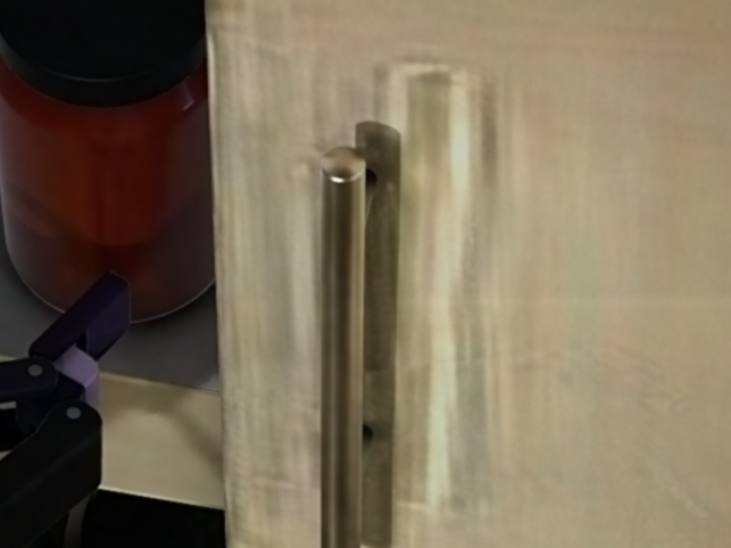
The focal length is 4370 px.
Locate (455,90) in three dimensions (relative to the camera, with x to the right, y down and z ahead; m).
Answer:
(0.024, -0.049, 1.165)

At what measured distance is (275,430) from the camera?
1319 millimetres

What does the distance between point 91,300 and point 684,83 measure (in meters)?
0.185

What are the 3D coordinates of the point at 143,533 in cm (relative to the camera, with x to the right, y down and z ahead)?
(-8.5, 10.0, 168.4)

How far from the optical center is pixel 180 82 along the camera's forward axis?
4.169 feet

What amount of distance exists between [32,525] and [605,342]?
17.7 centimetres

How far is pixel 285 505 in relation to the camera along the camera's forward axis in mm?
1352

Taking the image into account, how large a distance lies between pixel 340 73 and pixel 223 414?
7.10 inches

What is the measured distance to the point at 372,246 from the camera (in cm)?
123.1

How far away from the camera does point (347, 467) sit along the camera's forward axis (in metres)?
1.270

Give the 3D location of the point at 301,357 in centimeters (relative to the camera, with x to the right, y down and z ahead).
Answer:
(-1.9, 2.5, 128.4)

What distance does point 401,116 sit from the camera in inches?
46.42

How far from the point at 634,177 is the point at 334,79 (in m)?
0.086

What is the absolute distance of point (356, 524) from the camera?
129.9 cm

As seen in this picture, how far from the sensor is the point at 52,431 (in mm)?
1182

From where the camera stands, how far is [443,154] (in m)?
1.189
